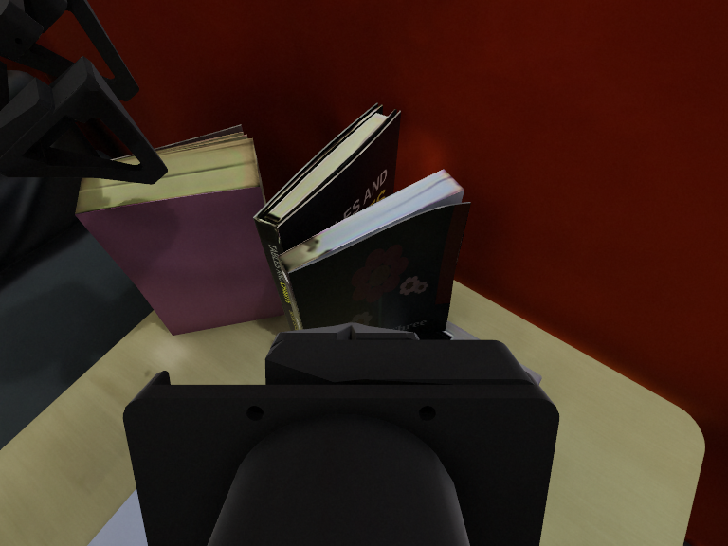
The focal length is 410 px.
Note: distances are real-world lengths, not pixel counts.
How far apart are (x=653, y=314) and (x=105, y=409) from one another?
0.521 meters

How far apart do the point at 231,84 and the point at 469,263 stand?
35.4 cm

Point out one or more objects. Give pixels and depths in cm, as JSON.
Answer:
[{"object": "black book", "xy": [356, 280], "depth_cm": 31.1}]

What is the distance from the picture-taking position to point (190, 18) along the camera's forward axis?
45.4 cm

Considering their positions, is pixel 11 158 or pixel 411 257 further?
pixel 411 257

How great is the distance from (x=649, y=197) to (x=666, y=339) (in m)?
0.159

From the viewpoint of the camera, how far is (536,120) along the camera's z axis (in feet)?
0.985

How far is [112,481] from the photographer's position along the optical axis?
37.3 cm

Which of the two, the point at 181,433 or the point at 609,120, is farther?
the point at 609,120

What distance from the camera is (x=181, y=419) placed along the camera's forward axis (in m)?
0.096

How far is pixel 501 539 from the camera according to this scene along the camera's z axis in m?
0.107

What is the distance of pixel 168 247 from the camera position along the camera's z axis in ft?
1.099

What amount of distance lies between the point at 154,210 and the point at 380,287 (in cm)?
18.1

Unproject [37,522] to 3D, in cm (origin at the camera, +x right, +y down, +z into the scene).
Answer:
(-28.2, 21.6, 35.5)

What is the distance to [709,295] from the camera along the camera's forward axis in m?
0.317

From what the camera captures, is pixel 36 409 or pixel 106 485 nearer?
pixel 106 485

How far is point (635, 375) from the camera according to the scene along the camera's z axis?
0.434m

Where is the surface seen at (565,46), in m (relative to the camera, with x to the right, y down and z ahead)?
(0.125, -0.140, 0.256)
